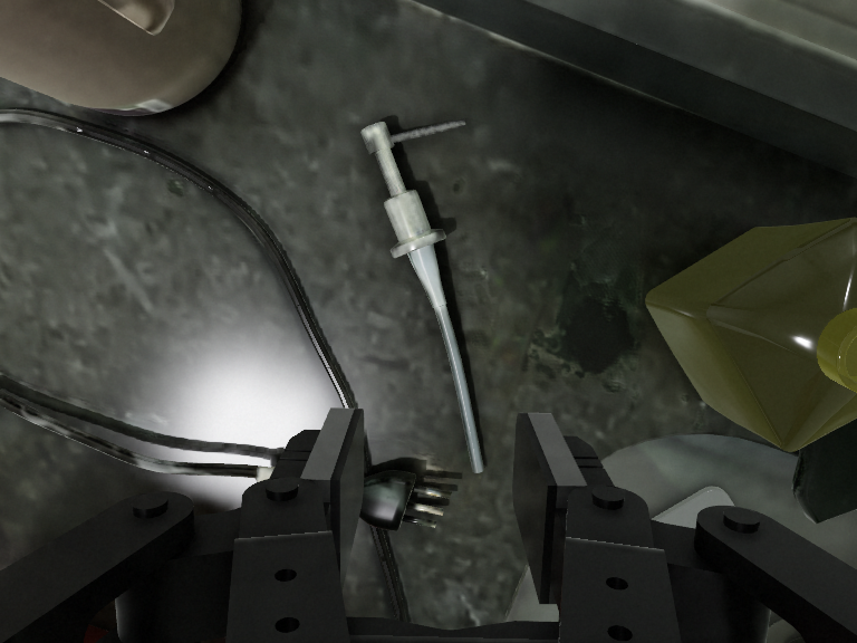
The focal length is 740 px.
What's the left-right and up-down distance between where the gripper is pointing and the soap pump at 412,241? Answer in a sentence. To line the gripper up with the soap pump, it should move 1.0 centimetres to the left and 1.9 centimetres up.
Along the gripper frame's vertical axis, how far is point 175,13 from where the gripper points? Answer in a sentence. For the arm to point straight at point 175,13, its up/down shift in the gripper's own frame is 11.3 centimetres up.
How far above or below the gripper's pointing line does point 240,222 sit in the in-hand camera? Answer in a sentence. In tool coordinates, the vertical delta from the gripper's pointing axis to point 240,222 is 2.5 centimetres up.
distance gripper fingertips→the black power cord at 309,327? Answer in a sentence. The separation between the fingertips and the black power cord at 309,327 measures 23.0 centimetres.
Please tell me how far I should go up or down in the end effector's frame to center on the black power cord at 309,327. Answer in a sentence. The up/down offset of the black power cord at 309,327 from the tool axis, in gripper coordinates, is 2.6 centimetres down.
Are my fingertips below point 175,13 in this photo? Yes.
